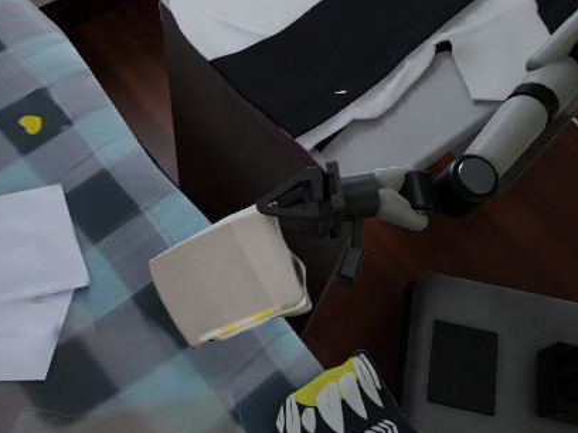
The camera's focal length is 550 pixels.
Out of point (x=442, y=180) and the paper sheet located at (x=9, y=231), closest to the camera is point (x=442, y=180).
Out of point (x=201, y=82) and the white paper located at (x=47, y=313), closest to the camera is the white paper located at (x=47, y=313).
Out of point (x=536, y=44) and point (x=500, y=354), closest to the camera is point (x=536, y=44).
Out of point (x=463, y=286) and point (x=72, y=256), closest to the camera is point (x=72, y=256).
